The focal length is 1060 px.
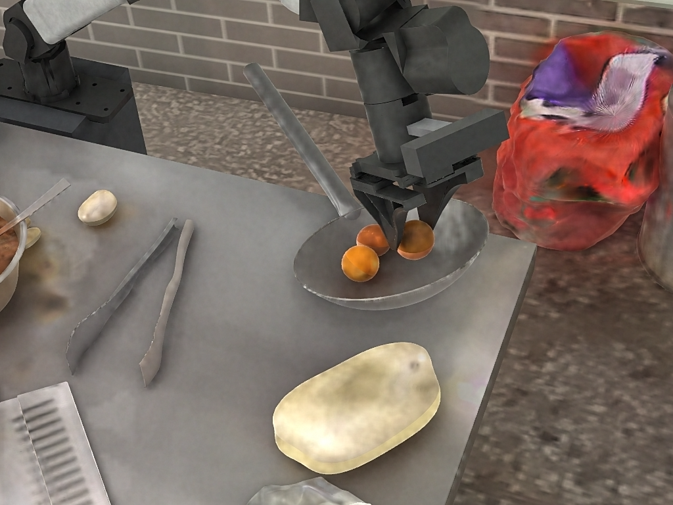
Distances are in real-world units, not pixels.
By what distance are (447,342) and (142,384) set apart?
29.1 cm

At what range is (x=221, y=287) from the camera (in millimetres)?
1077

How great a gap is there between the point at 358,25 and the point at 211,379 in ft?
1.17

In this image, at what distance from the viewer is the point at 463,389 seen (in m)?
0.97

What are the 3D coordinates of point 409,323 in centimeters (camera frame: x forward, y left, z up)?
(103.1, -7.2, -7.0)

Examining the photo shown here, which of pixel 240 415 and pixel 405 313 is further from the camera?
pixel 405 313

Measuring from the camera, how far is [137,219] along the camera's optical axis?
3.784 feet

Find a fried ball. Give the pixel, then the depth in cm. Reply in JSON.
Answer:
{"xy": [418, 242], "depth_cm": 101.2}

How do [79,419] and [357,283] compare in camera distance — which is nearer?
[79,419]

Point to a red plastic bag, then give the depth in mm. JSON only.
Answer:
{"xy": [604, 133], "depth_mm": 2054}

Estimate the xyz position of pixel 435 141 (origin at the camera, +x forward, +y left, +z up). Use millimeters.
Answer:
(861, -81, 91)

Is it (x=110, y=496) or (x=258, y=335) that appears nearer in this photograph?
(x=110, y=496)

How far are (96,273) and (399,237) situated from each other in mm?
325

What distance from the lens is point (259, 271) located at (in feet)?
3.58

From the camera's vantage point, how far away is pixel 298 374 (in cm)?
99.3

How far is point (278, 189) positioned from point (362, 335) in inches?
9.25

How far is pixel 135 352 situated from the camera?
1.02m

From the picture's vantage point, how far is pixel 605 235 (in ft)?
7.17

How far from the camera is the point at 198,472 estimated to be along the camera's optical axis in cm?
92.2
